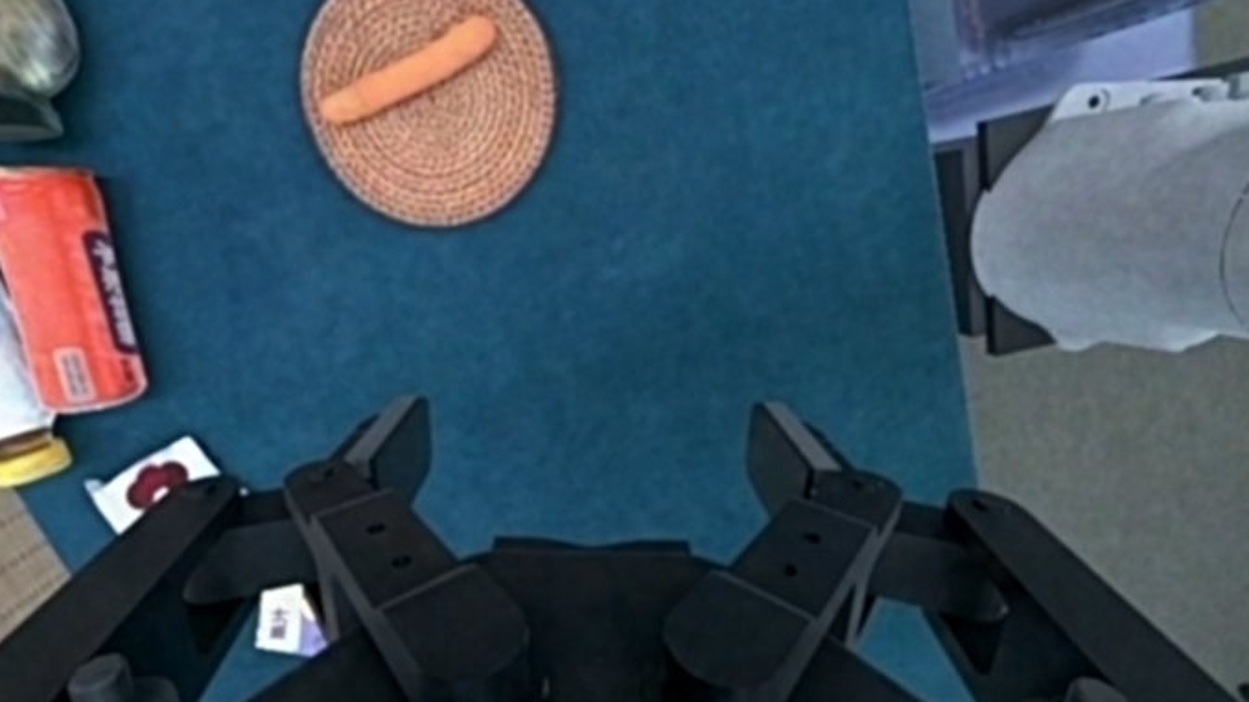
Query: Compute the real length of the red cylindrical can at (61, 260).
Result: ~147 mm
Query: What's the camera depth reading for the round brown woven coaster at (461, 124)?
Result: ~359 mm
